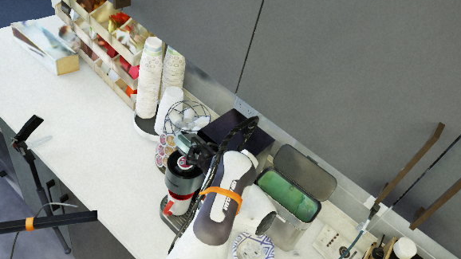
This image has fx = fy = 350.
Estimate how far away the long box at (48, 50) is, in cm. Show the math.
Physical size ≈ 37.9 cm
Opposite edges: (15, 22), (74, 71)
Size in the image = √((74 - 15)² + (71 - 22)²) = 77 px
Distance = focal length · physical size / size in the image = 350 · 37.9 / 77 = 172.3 cm
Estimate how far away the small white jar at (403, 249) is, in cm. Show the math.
Physical size ≈ 7.2 cm
Opposite edges: (397, 256), (412, 241)
Size in the image = √((412 - 397)² + (256 - 241)²) = 21 px
Distance = focal length · physical size / size in the image = 350 · 7.2 / 21 = 120.0 cm
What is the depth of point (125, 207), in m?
1.263
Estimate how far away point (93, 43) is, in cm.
159.7
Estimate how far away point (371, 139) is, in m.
0.744
